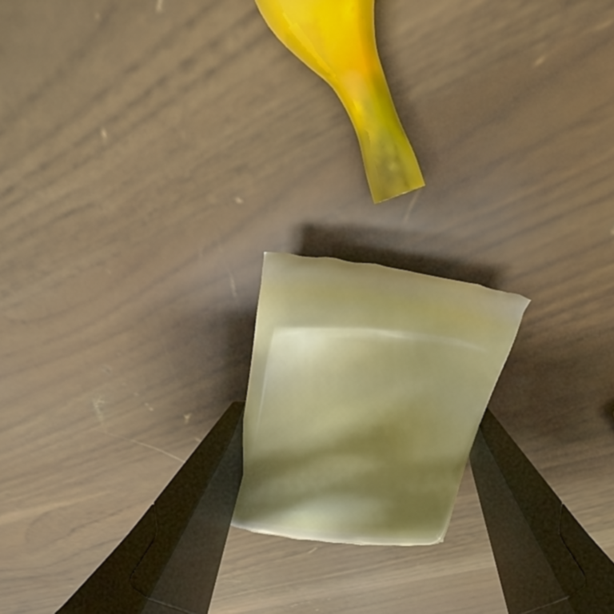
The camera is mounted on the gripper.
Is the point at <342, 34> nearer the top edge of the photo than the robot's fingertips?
yes
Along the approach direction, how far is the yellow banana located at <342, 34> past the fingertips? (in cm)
3 cm
